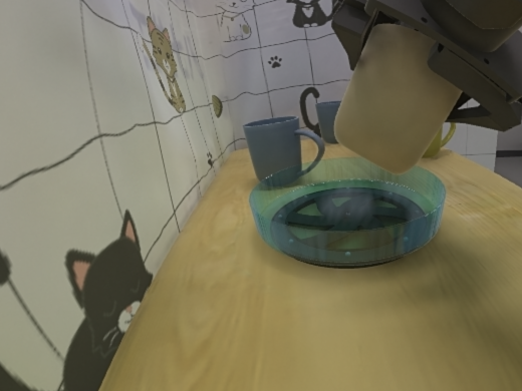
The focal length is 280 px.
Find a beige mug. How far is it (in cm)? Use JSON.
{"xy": [402, 102], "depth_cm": 16.2}
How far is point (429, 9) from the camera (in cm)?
9.9
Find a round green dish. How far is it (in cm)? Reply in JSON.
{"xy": [317, 203], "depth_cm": 32.7}
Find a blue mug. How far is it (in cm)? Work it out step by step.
Position in the image: (266, 148)
Edge pixels: (250, 153), (317, 134)
Span in the image = sqrt((317 - 250)**2 + (153 - 134)**2) = 70 px
Physical span ~ 10.4 cm
Distance from the camera = focal length * physical span / span in the image = 280 * 10.4 / 70 = 41.6 cm
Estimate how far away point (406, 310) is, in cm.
18.0
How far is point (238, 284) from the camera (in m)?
0.240
